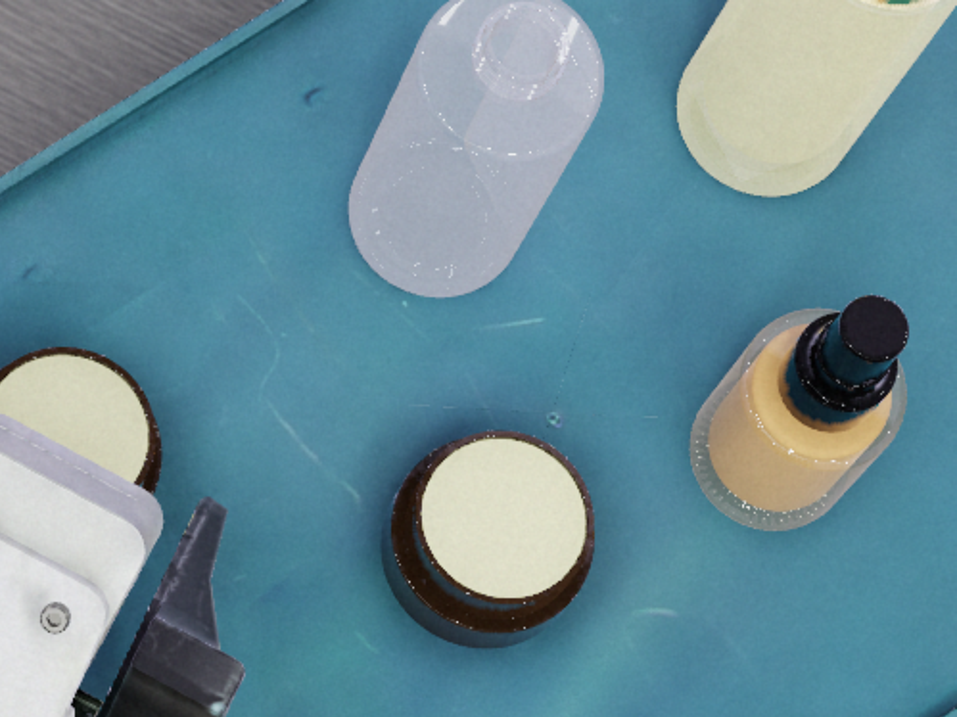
<question>Check whether the width of the cosmetic jar near <476, 558> is under 74 mm.
Options: Yes | No</question>
<answer>Yes</answer>
<question>camera to the cosmetic jar near <476, 558> distance pls
Options: 391 mm | 1056 mm | 643 mm | 1737 mm</question>
<answer>1056 mm</answer>
<question>Checking: how far is the cosmetic jar near <476, 558> from the foundation bottle near <746, 434>?
Options: 65 mm | 31 mm | 45 mm | 21 mm</question>
<answer>65 mm</answer>
